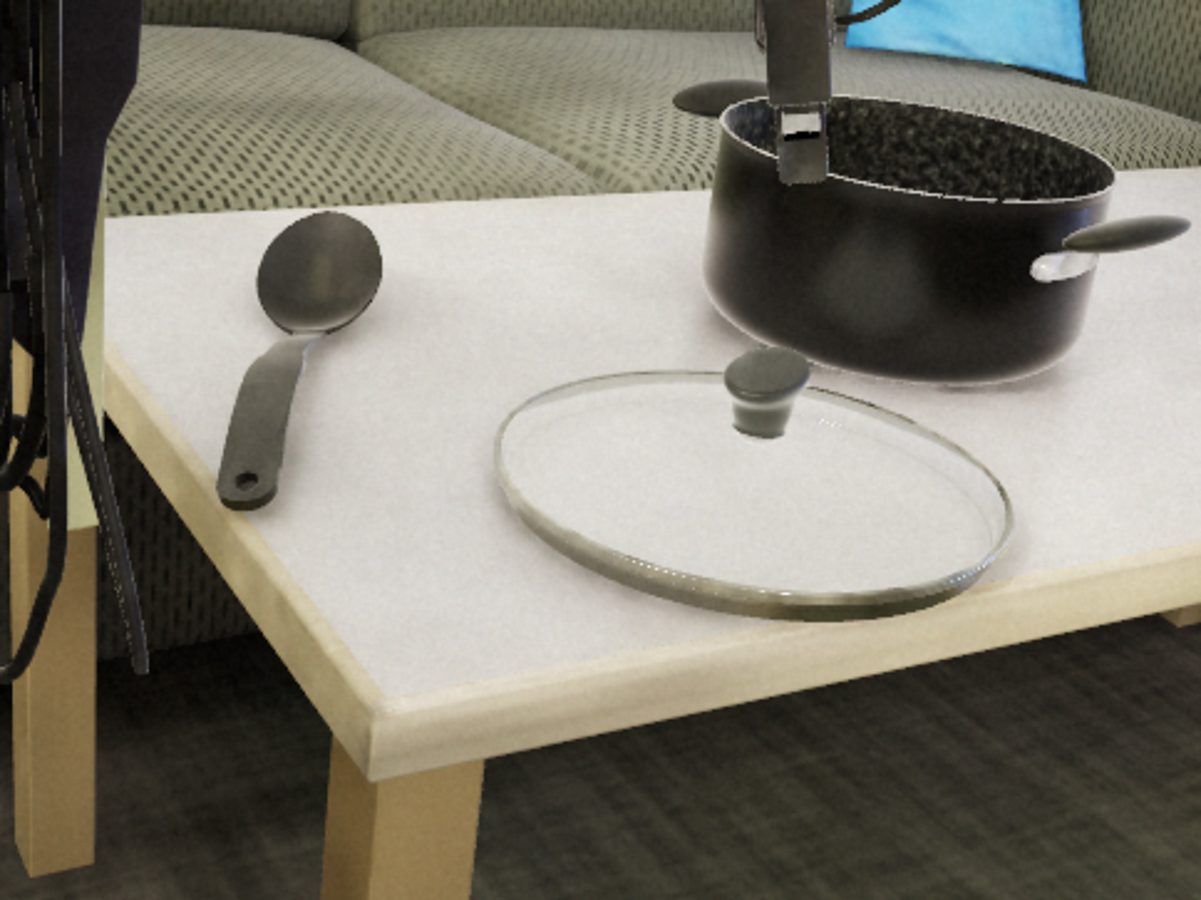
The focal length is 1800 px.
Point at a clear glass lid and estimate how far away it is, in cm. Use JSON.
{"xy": [626, 477], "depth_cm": 75.5}
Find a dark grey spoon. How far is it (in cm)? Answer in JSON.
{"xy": [296, 271], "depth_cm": 98.5}
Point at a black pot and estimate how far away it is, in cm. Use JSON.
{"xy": [971, 261], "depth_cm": 93.1}
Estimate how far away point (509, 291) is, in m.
1.05
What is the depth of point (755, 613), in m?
0.71
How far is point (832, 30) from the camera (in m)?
0.80
